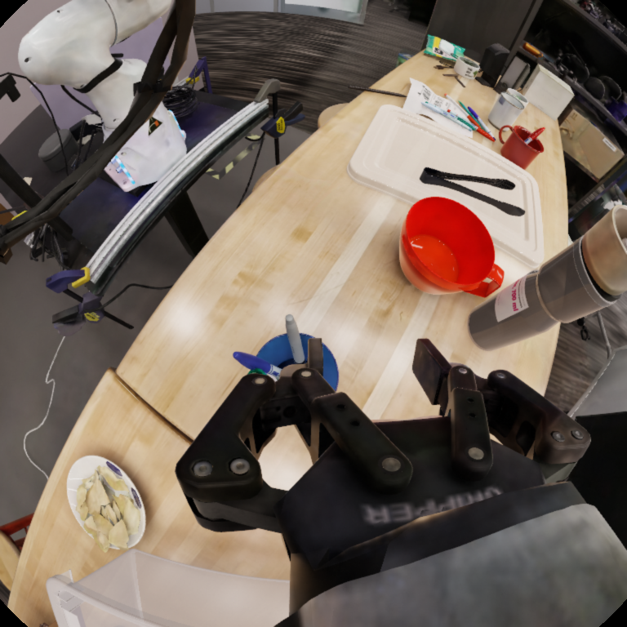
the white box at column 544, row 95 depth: 24.2 inches.
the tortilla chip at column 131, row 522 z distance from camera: 10.3 inches.
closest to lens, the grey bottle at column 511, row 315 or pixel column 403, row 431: Pixel column 403, row 431.
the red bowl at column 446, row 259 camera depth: 16.5 inches.
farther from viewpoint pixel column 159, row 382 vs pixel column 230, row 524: Pixel column 159, row 382.
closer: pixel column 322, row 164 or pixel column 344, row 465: Pixel column 344, row 465.
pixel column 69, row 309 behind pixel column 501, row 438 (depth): 13.9 inches.
